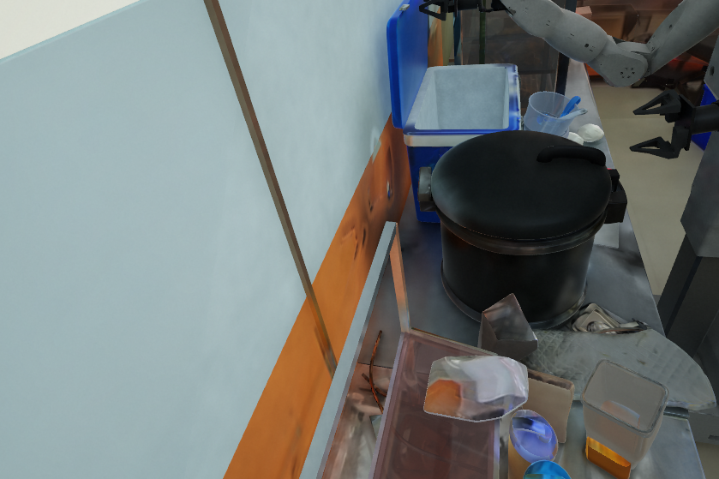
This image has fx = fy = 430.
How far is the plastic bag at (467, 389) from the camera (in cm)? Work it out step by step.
Physical size: about 17.1 cm
Endpoints: (426, 389), (528, 389)
Apparent size = 528 - 426 = 102 px
Depth = focal length * physical size / apparent size = 430 * 17.1 / 102 = 72.1 cm
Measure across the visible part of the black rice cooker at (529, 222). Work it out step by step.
Physical size: about 49.1 cm
Endpoints: (501, 131), (560, 323)
Apparent size = sqrt((560 - 501)^2 + (323 - 131)^2) = 201 px
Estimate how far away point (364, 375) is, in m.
1.017
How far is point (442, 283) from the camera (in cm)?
121.0
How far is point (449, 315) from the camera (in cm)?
115.4
